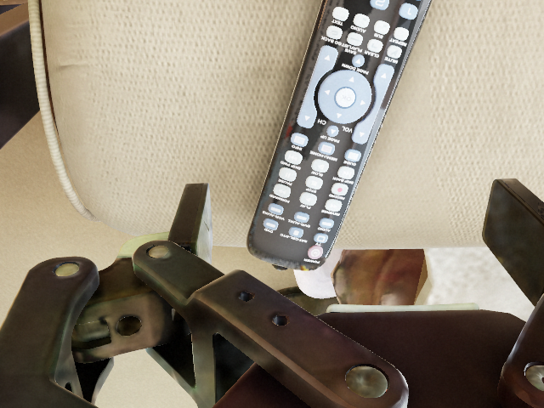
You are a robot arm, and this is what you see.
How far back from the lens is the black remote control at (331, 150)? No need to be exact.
26 cm.
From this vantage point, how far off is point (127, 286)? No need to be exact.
11 cm.
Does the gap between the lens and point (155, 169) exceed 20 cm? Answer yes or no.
Yes.
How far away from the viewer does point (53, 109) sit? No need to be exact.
31 cm.
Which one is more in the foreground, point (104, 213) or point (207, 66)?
Point (207, 66).
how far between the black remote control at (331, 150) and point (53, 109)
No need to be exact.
17 cm.
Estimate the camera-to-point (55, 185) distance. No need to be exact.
110 cm.
